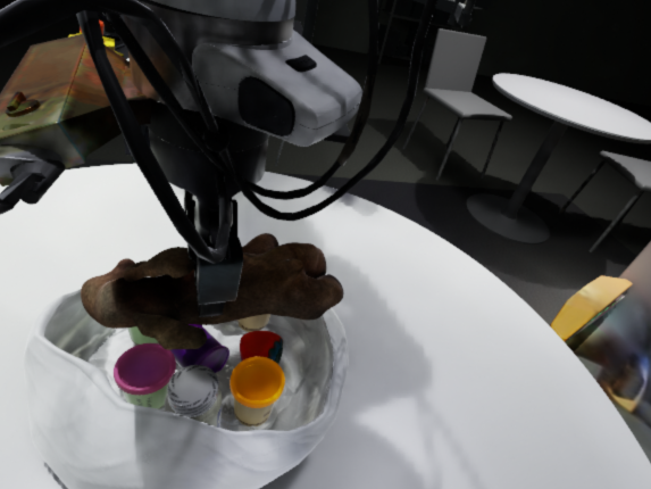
<question>the spot at pixel column 217, row 134 further than 0.47 m from cam
(Y/N)</question>
<answer>N.</answer>
<question>Depth to the orange lid play dough tub at column 251, row 420, please. I need it in m.</question>
<answer>About 0.379 m.</answer>
<question>Quick check: how far is the orange lid play dough tub at column 251, row 420 from the brown plush animal at column 143, row 297? I need it in m.</question>
<answer>About 0.160 m.</answer>
<question>Camera-to-brown plush animal at column 143, row 297 range? I need it in m.</question>
<answer>About 0.311 m.</answer>
<question>What is the distance between the camera and the spot at pixel column 526, row 295? I need it in m.</question>
<answer>About 1.874 m.</answer>
<question>What is the true 3D distance from the spot at pixel column 267, row 105 to the spot at pixel column 290, row 346? I need it in m.</question>
<answer>About 0.334 m.</answer>
<question>Estimate the distance between the camera and the spot at pixel column 386, row 204. I need it in m.</question>
<answer>About 2.262 m.</answer>
